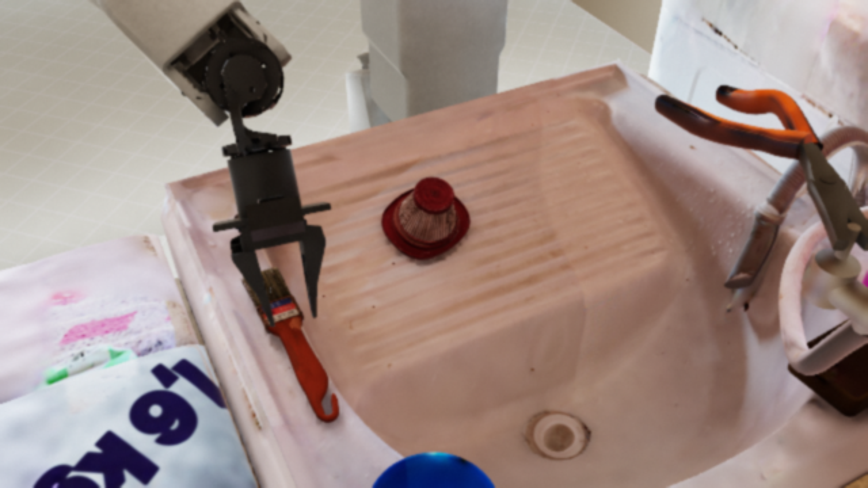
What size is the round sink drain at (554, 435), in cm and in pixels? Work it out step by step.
Real span ≈ 7.7 cm
Edges: (523, 435), (587, 435)
Span in the image = 587 - 523 = 64 px
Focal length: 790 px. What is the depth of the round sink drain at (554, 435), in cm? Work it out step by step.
Distance = focal length · real span / span in the image = 790 · 7.7 / 64 = 95.0 cm
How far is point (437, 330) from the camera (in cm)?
89.0
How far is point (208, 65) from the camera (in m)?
0.665
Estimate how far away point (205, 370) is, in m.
0.751
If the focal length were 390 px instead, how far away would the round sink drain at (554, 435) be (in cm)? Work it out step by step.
Distance = focal length · real span / span in the image = 390 · 7.7 / 64 = 46.9 cm
